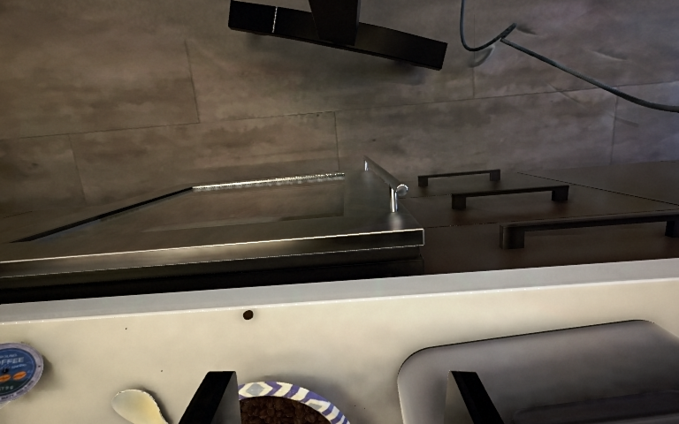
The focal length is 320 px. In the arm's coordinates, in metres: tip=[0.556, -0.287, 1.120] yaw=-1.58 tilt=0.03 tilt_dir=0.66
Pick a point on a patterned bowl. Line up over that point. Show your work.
Patterned bowl: pixel (274, 386)
Spot straight below the gripper: (345, 159)
Gap right in the image ≈ -0.056 m
Gap up in the image ≈ -0.125 m
Image right, in the arm's axes = (cos(yaw), sin(yaw)) = (cos(-1.58), sin(-1.58)) = (-0.009, -1.000)
Image up, in the arm's axes = (-sin(yaw), cos(yaw)) = (1.000, -0.009)
Move = gap right × image right + gap up × image up = -0.056 × (-0.009, -1.000) + (-0.125) × (1.000, -0.009) = (-0.124, 0.057) m
New position = tip + move = (0.556, -0.287) + (-0.124, 0.057) = (0.432, -0.230) m
Distance to move = √((-0.124)² + 0.057²) = 0.136 m
Lined up before moving (within 0.02 m)? 0.136 ≥ 0.02, so no
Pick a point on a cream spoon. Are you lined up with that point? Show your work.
Cream spoon: pixel (137, 402)
Spot straight below the gripper: (345, 159)
Gap right in the image ≈ -0.196 m
Gap up in the image ≈ -0.175 m
Image right, in the arm's axes = (cos(yaw), sin(yaw)) = (cos(-1.58), sin(-1.58)) = (-0.009, -1.000)
Image up, in the arm's axes = (-sin(yaw), cos(yaw)) = (1.000, -0.009)
Move = gap right × image right + gap up × image up = -0.196 × (-0.009, -1.000) + (-0.175) × (1.000, -0.009) = (-0.173, 0.198) m
New position = tip + move = (0.556, -0.287) + (-0.173, 0.198) = (0.383, -0.089) m
Distance to move = √((-0.173)² + 0.198²) = 0.263 m
Lined up (within 0.02 m)? 0.263 ≥ 0.02, so no
